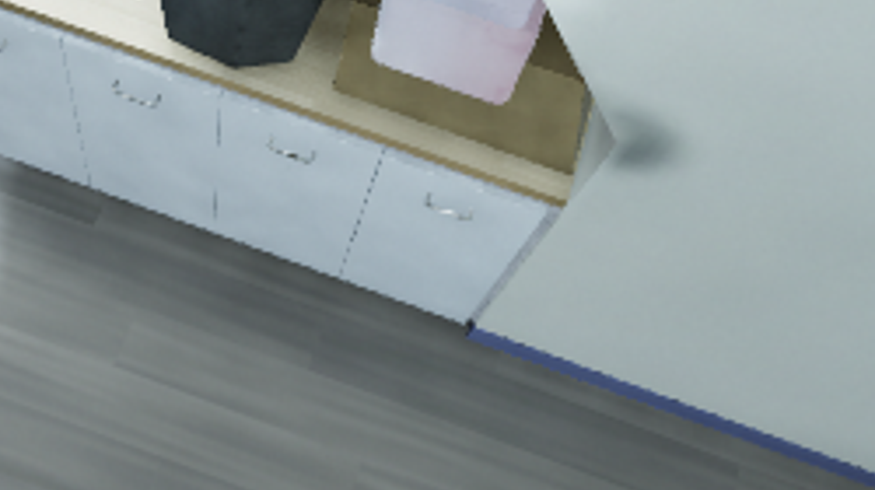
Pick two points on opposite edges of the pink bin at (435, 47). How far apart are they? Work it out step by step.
Physical size ≈ 25.8 cm
Edges: (378, 21), (531, 52)
Apparent size = √((531 - 378)² + (52 - 21)²) = 156 px
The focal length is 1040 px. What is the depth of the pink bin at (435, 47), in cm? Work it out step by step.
Depth = focal length · physical size / apparent size = 1040 · 25.8 / 156 = 172.0 cm
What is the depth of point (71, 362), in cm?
280.7
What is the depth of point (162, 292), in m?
2.918
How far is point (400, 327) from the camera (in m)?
2.950
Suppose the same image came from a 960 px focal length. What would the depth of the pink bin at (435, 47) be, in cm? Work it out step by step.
Depth = focal length · physical size / apparent size = 960 · 25.8 / 156 = 158.8 cm
